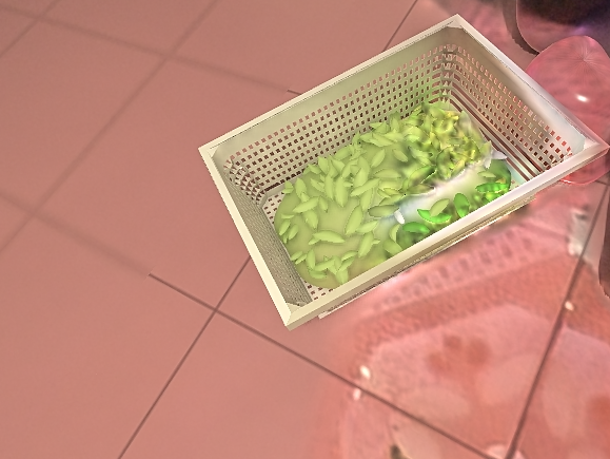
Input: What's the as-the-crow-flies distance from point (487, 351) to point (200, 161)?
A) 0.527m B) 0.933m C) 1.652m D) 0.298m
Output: A)
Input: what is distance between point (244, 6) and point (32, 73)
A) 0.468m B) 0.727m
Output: A)
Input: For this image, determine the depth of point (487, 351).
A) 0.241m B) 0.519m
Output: B)
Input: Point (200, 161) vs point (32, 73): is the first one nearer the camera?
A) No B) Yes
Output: B)
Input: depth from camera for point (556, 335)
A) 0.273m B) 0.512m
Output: B)
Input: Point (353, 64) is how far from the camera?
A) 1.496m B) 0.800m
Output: B)
